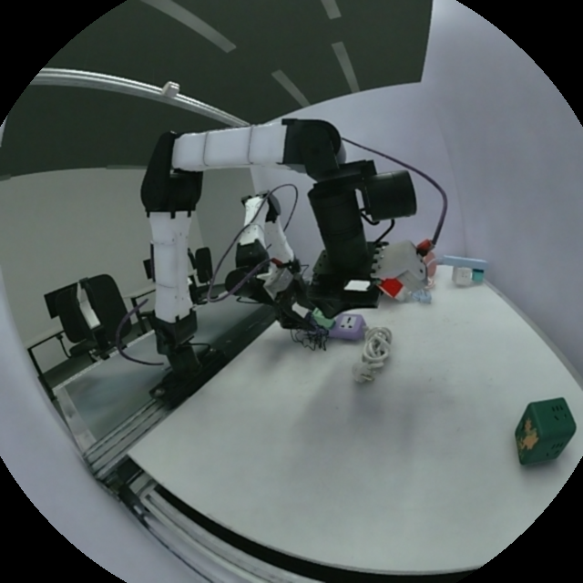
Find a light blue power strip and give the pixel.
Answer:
[477, 263]

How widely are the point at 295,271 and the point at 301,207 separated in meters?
0.429

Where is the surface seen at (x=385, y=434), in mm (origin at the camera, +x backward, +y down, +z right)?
(-240, 183, 121)

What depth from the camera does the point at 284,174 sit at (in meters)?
1.128

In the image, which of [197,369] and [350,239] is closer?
[350,239]

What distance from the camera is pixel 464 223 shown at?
2.672 feet

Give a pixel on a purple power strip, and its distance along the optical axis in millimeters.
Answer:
[342,326], 513 millimeters

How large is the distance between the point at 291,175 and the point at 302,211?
209mm

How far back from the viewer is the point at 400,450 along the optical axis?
20.8 cm

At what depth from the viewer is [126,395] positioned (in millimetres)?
411

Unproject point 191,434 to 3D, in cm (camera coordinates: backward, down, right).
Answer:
(-29.8, 22.9, -16.0)

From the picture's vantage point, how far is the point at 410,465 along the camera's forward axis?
0.602 ft

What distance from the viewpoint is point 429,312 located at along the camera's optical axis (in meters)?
0.528

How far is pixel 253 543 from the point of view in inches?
6.47

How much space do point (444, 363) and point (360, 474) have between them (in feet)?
0.813

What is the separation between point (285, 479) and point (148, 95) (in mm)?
1178

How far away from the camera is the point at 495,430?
169mm

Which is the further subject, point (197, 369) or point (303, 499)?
point (197, 369)

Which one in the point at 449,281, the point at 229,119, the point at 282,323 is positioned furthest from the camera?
the point at 229,119
